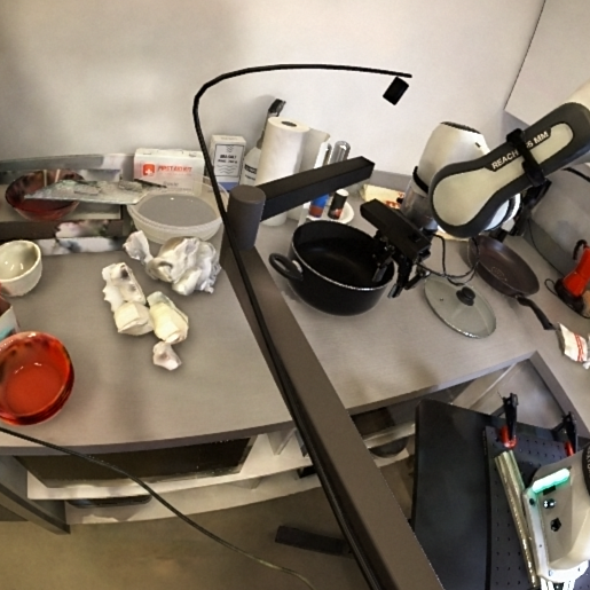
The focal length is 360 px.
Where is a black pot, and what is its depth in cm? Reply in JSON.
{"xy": [346, 259], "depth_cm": 92.6}
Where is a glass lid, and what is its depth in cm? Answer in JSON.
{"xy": [439, 292], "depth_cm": 90.0}
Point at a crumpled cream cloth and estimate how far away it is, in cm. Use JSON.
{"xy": [128, 306], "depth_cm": 62.1}
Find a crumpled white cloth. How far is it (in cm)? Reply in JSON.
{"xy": [198, 260], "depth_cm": 76.2}
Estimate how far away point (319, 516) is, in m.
1.26
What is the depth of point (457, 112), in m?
1.15
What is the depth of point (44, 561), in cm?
86.9
